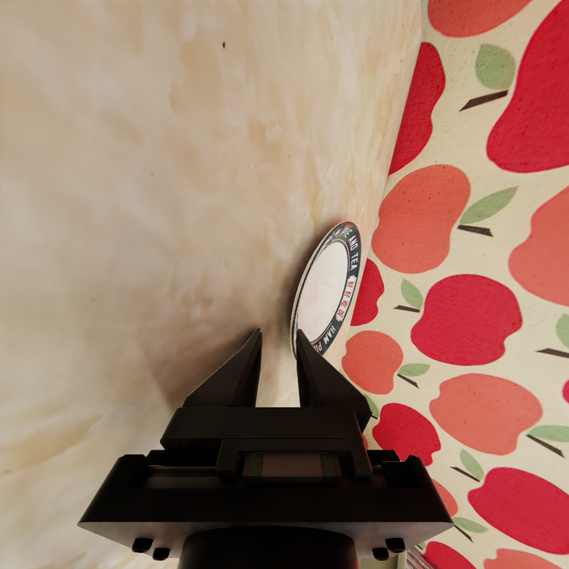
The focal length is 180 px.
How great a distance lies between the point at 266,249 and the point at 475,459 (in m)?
0.62

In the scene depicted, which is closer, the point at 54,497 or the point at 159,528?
the point at 159,528

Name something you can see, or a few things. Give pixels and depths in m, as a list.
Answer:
- white plate (319, 323): 0.245 m

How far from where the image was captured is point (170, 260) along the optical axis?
0.08 m

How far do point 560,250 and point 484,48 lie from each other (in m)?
0.29

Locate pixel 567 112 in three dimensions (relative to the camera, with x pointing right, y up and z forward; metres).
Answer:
(0.345, 0.210, 0.215)

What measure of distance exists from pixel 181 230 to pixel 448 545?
35.67 inches

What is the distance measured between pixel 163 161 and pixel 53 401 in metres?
0.10

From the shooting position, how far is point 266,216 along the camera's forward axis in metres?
0.12

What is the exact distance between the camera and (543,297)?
0.26m

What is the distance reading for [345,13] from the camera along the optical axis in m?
0.13

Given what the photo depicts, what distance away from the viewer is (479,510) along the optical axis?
0.39 m

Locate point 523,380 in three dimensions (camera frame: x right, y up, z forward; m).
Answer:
(0.406, -0.164, 0.299)

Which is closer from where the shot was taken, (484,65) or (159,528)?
(159,528)

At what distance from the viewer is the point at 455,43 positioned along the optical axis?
25.0 centimetres

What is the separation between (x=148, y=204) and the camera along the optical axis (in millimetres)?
70

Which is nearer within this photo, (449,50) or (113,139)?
(113,139)

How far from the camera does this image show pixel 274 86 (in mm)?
99
